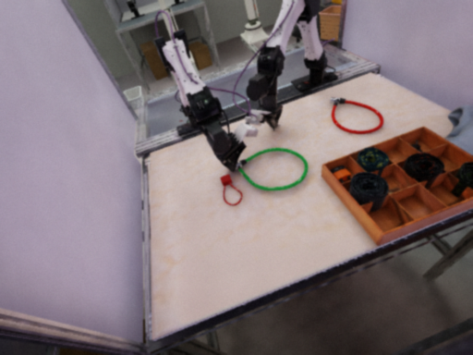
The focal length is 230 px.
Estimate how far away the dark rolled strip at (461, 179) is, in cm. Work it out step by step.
True size ≈ 7.3 cm
Endpoints: (461, 164), (461, 193)
Size in pixels = 193 − 164 = 29 px
Distance from the camera = focal length × true size ÷ size in pixels = 230 × 7.3 ÷ 29 = 57.9 cm
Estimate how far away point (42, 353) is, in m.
0.557
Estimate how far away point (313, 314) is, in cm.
128.7
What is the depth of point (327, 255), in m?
0.577
